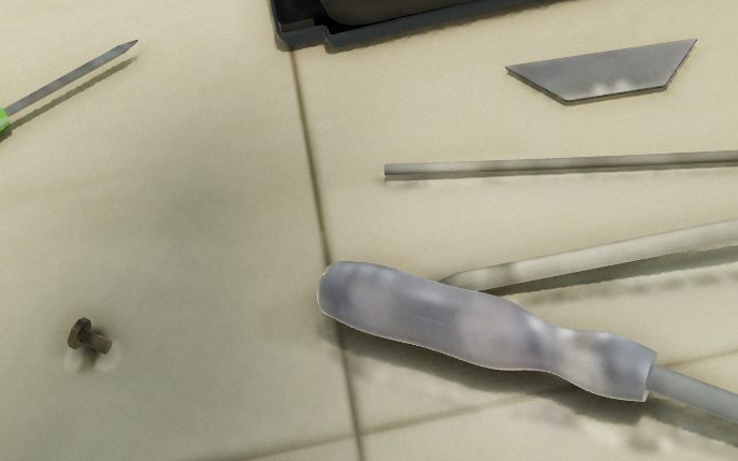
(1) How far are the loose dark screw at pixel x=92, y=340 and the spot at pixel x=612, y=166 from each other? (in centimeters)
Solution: 15.0 cm
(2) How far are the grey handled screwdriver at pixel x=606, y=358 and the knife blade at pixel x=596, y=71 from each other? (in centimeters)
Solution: 11.3 cm
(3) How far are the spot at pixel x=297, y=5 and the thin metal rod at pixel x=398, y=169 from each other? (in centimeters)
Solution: 7.7 cm
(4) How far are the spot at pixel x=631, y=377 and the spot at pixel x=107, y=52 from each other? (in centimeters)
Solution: 20.6 cm
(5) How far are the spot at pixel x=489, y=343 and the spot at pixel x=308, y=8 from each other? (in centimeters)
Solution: 14.8 cm
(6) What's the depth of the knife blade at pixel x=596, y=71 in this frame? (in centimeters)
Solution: 35.6 cm
